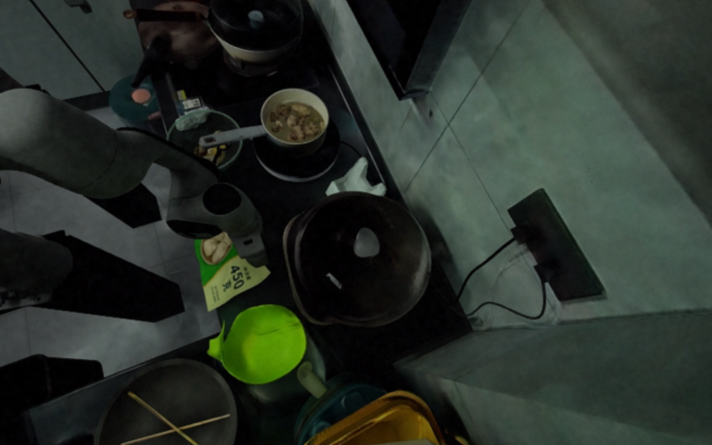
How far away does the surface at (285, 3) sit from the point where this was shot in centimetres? ~111.8 centimetres
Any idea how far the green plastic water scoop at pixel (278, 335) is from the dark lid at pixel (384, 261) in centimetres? ~38.4 centimetres
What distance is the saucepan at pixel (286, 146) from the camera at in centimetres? ~92.7 centimetres
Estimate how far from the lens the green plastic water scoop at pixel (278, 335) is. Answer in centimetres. ~87.2 centimetres
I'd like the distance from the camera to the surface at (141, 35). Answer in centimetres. ~110.0 centimetres
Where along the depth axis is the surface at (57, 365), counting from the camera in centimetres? ~86.2 centimetres
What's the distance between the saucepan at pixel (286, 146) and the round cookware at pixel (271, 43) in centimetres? ~33.5 centimetres
